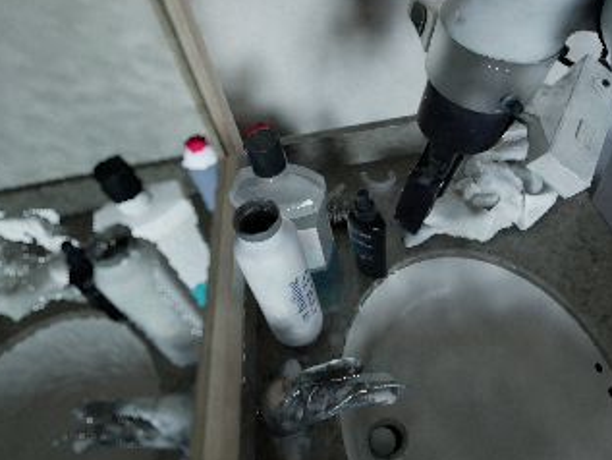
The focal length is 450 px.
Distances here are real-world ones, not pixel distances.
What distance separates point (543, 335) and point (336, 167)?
444 mm

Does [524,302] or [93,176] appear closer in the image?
[93,176]

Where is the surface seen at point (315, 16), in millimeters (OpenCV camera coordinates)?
(15, -317, 637)

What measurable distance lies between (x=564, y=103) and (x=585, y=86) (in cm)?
3.4

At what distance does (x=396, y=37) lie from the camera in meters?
0.669

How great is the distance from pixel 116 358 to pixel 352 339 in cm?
42.5

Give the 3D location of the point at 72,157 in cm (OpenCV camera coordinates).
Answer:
(-15.3, -4.9, 29.9)

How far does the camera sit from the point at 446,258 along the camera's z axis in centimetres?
70.8

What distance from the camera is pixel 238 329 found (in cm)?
56.5

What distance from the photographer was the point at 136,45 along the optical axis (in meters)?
0.424

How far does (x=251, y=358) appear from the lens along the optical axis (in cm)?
62.3

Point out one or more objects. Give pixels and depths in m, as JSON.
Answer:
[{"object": "black bottle", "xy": [375, 267], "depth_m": 0.658}, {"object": "faucet", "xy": [294, 445], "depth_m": 0.556}, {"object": "tall white bottle", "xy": [288, 300], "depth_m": 0.533}]

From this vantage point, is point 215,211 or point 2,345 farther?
point 215,211

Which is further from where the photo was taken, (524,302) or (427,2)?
(524,302)

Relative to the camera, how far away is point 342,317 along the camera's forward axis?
25.98 inches

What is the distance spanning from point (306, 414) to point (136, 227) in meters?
0.304

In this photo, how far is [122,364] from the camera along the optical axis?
0.327 m

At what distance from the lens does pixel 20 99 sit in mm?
256
